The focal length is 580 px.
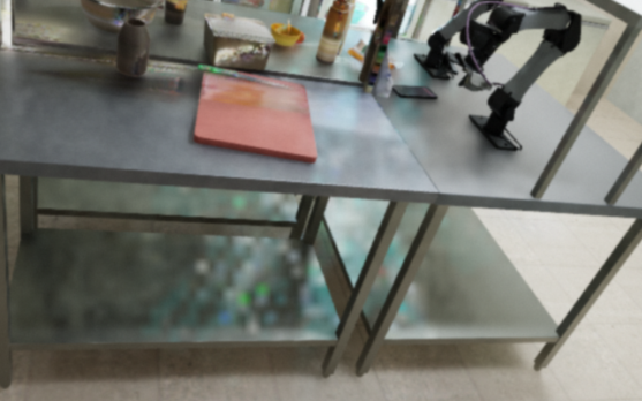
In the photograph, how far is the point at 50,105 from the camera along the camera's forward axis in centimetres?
143.1

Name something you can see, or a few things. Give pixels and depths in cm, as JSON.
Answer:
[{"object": "squeeze bottle", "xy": [330, 39], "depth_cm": 203.7}, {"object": "red cutting board", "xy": [228, 118], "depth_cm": 158.1}, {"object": "rectangular container", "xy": [239, 28], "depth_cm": 187.3}, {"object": "brown container", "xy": [130, 46], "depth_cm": 160.6}, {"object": "rectangular tub", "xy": [217, 54], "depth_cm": 181.8}, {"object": "steel bowl", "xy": [141, 0], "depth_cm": 196.9}]

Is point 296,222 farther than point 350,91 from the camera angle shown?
Yes

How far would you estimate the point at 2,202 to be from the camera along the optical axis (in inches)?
52.22

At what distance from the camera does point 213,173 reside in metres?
1.384

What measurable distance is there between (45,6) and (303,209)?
3.931 feet

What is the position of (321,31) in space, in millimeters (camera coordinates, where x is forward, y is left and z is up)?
(2379, 0, 689)

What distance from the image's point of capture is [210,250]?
2.150m

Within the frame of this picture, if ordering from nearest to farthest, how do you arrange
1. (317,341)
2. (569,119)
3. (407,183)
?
(407,183) → (317,341) → (569,119)

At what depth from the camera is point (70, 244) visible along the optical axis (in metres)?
1.978

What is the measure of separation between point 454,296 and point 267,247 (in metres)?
0.754

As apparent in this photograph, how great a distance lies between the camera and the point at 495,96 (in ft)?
6.326

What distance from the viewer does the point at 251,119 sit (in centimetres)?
161.0

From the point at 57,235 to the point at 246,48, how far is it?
3.036 ft

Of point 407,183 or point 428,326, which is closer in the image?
point 407,183

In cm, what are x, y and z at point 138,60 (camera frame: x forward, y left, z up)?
(164.0, 52.1, 40.1)

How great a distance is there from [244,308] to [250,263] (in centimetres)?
22.9

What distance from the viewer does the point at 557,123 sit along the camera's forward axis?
226.8cm
